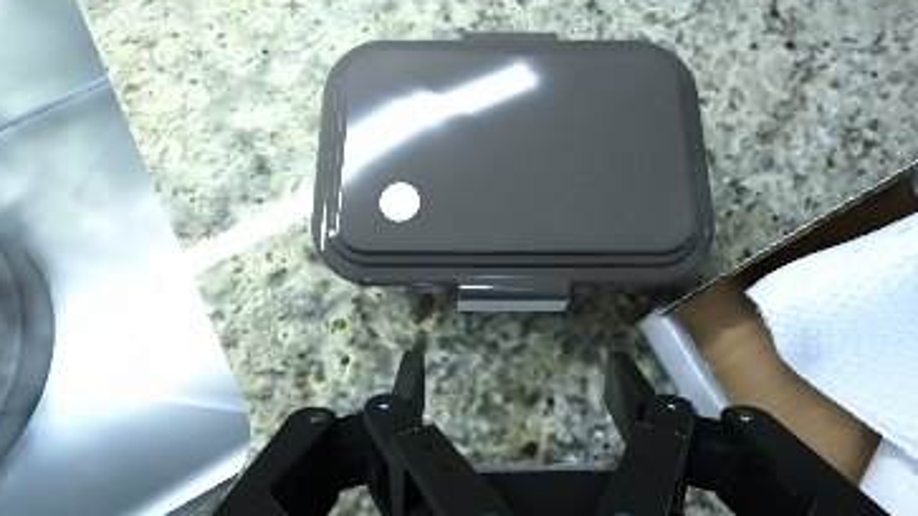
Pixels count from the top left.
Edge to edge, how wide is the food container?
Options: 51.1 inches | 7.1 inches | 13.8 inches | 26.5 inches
7.1 inches
